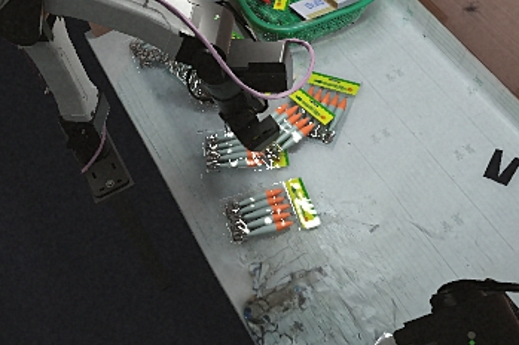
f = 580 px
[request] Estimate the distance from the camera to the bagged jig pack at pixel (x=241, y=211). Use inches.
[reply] 39.9 inches
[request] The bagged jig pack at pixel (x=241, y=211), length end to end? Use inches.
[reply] 6.4 inches
